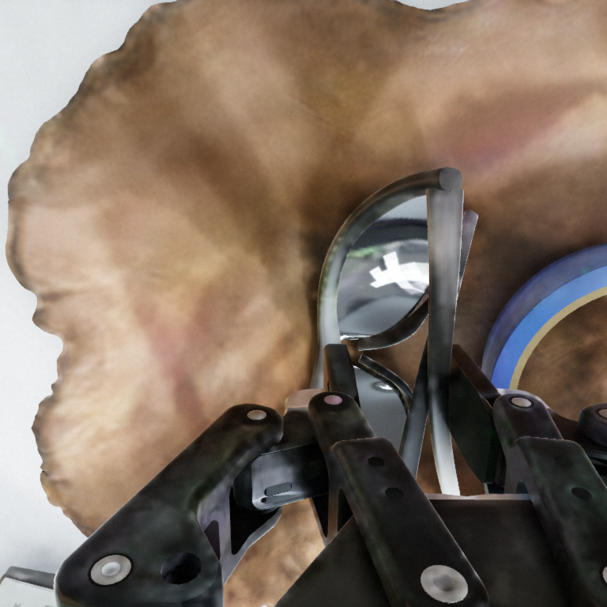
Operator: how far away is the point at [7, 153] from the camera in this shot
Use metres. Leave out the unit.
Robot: 0.182
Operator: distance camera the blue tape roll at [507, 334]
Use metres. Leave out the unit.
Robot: 0.172
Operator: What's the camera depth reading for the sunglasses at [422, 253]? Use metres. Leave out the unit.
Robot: 0.175
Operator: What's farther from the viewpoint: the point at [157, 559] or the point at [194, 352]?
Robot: point at [194, 352]
